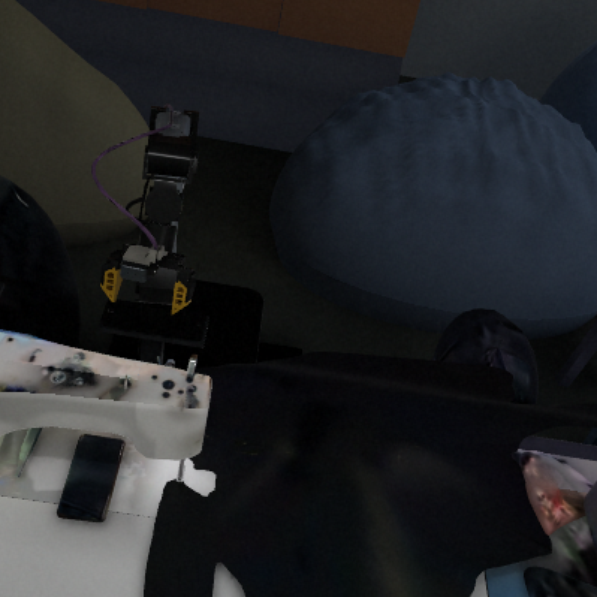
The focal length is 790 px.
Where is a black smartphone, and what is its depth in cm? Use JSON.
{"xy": [96, 466], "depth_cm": 132.7}
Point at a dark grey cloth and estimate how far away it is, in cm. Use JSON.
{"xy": [404, 500], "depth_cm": 131.6}
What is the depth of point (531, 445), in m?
1.540
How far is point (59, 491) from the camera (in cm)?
129.0
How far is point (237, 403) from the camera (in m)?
1.478
